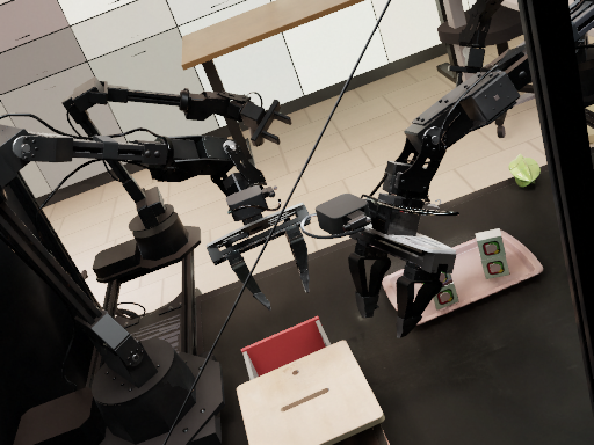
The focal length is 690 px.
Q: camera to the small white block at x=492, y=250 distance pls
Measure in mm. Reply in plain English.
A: I'd estimate 1008 millimetres.
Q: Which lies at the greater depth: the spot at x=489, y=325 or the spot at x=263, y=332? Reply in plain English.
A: The spot at x=263, y=332 is farther.
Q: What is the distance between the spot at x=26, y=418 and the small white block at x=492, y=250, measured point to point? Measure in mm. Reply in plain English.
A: That's roughly 718 millimetres.
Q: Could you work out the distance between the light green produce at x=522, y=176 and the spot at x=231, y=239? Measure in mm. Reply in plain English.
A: It comes to 573 millimetres.
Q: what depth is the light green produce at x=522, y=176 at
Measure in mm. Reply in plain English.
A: 1215 millimetres.
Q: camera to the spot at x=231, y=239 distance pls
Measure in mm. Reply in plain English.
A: Around 933 millimetres.
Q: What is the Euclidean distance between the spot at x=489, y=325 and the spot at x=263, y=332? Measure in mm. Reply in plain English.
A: Around 364 millimetres.
